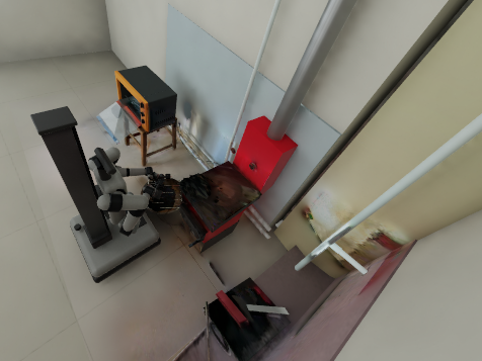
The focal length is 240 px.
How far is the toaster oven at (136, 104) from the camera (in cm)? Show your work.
Physical size: about 56.1 cm
Opposite edges: (124, 69), (146, 132)
Apparent size = sqrt((146 - 124)^2 + (132 - 69)^2) = 67 px
Depth = focal length * physical size / apparent size = 240 * 56.1 / 67 = 201.0 cm
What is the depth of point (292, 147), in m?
1.400
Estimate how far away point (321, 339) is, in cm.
101.4
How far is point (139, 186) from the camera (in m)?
2.162
